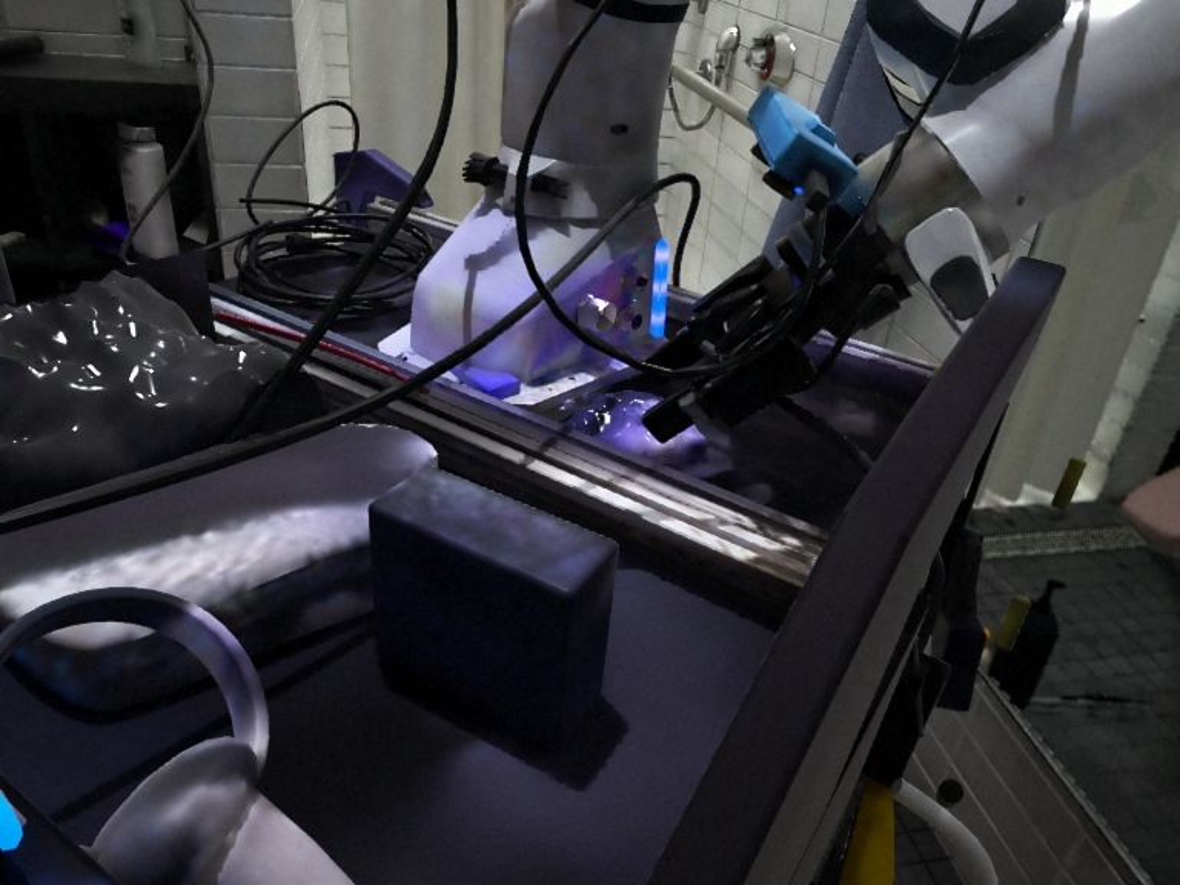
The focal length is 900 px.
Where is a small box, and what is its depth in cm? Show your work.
Pixel: (520, 606)
Opposite edges: (370, 557), (606, 653)
Size in the image = sqrt((606 - 370)^2 + (653 - 557)^2) = 255 px
Real size ≈ 10.6 cm
Distance from the camera = focal length * real size / size in the image = 900 * 10.6 / 255 = 37.4 cm
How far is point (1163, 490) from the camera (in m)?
0.965
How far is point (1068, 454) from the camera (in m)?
1.099
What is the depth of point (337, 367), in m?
0.580
